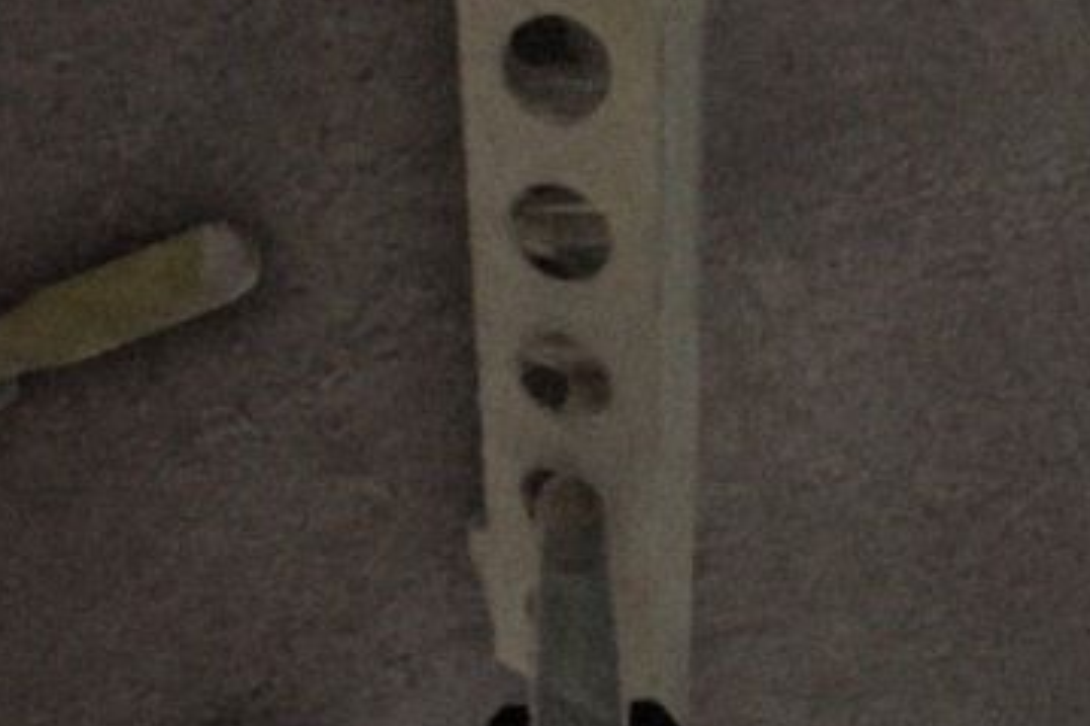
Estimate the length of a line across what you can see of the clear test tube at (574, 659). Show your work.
Actual size ≈ 1.1 cm
Edges: (529, 659), (627, 659)
Size in the image = 627 − 529 = 98 px
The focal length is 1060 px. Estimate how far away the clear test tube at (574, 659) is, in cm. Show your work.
Distance = focal length × actual size ÷ size in the image = 1060 × 1.1 ÷ 98 = 11.9 cm
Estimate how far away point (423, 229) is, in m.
0.192
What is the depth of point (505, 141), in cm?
14.5
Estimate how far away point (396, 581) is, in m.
0.221
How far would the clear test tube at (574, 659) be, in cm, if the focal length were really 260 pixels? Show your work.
Distance = focal length × actual size ÷ size in the image = 260 × 1.1 ÷ 98 = 2.9 cm
